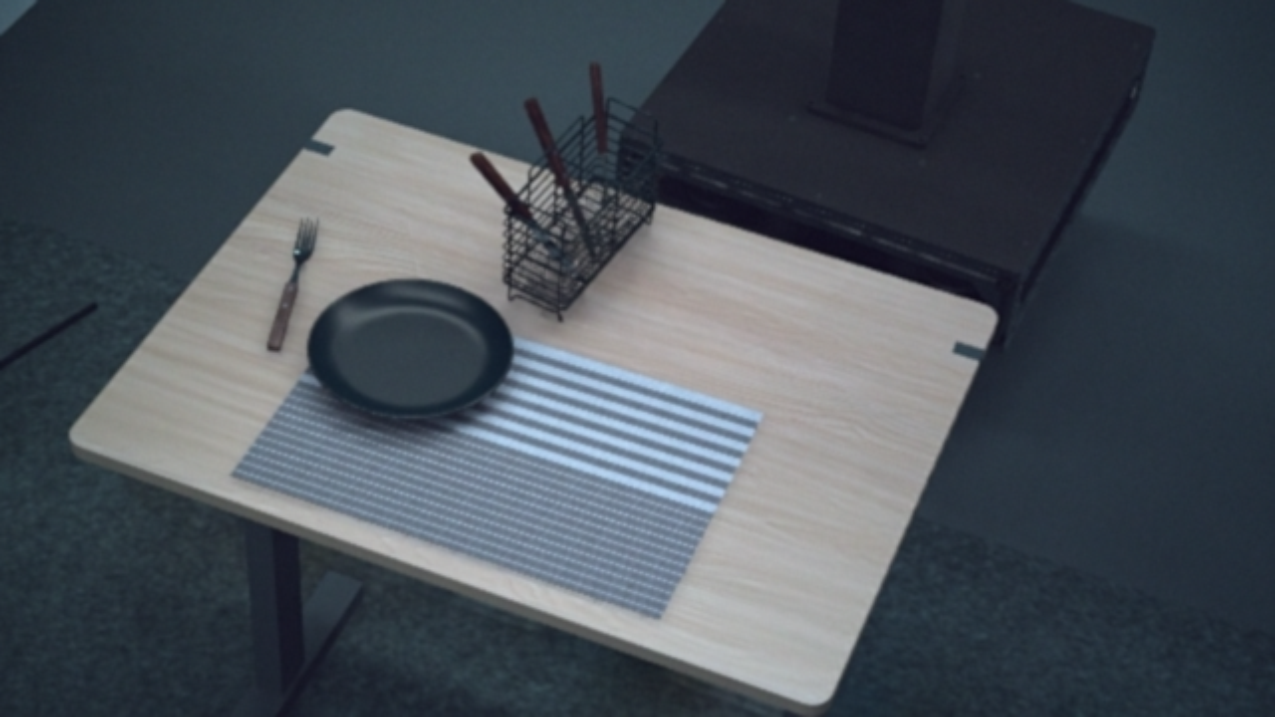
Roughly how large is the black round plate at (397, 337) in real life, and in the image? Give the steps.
Real size ≈ 21.1 cm
Edge pixels: (306, 349), (513, 349)
Size in pixels = 513 - 306 = 207 px
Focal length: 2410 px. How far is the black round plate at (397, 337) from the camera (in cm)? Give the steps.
Distance = focal length × real size / size in pixels = 2410 × 21.1 / 207 = 245.7 cm
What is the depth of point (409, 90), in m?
3.903
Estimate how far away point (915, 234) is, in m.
3.080
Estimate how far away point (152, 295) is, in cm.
351.4
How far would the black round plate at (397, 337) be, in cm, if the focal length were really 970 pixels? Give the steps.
Distance = focal length × real size / size in pixels = 970 × 21.1 / 207 = 98.9 cm
